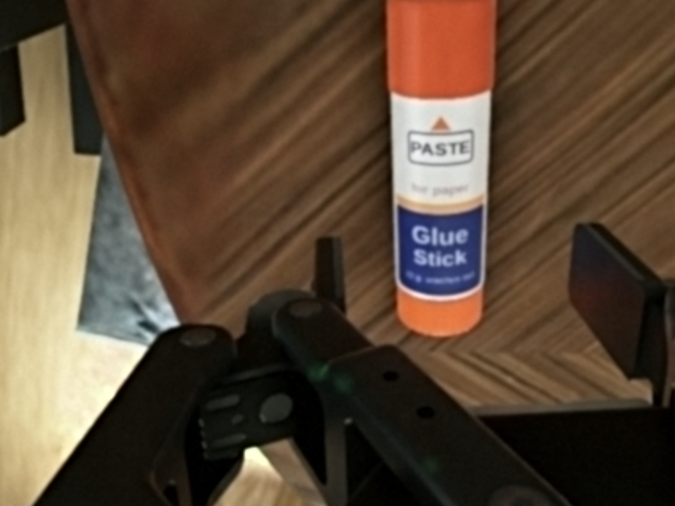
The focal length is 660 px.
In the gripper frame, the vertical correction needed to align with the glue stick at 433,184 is 1.5 cm up.
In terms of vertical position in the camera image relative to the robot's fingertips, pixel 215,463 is further down.
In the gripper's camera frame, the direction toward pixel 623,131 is up.
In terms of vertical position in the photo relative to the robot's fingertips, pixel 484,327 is further down.
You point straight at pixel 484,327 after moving 2.2 cm to the right and 4.8 cm down.
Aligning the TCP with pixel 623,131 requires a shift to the right.
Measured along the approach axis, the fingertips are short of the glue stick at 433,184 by 1.5 cm.
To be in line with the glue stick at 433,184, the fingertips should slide 0.3 cm to the left.
